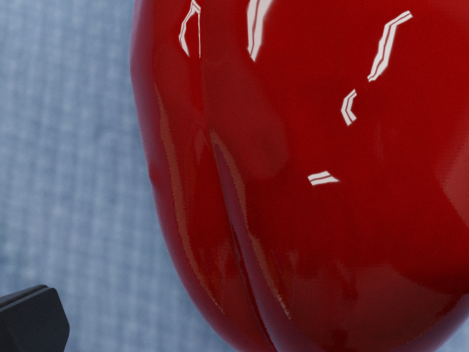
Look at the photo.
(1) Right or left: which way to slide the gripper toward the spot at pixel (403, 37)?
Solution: Right
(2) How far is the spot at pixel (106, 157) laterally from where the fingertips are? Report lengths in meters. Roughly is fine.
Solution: 0.05 meters left
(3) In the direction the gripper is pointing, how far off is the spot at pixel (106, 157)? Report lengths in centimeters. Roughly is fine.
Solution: About 6 centimeters
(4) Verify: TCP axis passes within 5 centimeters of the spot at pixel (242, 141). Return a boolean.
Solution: True
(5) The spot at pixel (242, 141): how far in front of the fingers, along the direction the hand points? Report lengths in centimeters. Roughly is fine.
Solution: About 1 centimeter
